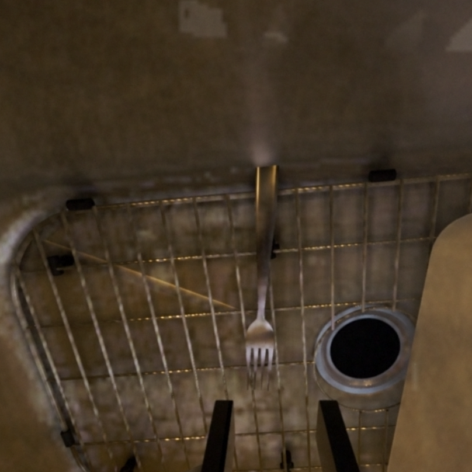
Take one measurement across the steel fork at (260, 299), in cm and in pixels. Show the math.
Real span ~ 19.5 cm
Edge pixels: (259, 387), (262, 166)
Span in the image = sqrt((262 - 259)**2 + (387 - 166)**2) = 221 px
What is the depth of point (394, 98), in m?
0.10
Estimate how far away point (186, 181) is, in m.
0.22
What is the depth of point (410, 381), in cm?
24.2
